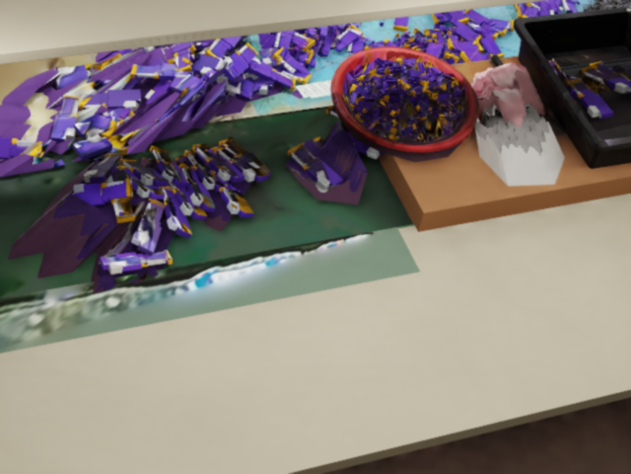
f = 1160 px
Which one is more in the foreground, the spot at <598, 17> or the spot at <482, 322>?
spot at <482, 322>
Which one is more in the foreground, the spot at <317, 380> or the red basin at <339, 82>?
spot at <317, 380>
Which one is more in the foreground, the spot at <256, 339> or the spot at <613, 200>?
spot at <256, 339>
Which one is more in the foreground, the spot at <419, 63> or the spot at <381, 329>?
spot at <381, 329>
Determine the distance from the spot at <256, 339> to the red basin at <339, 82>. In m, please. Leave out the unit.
0.66
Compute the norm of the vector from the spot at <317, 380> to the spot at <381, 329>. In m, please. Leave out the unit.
0.18
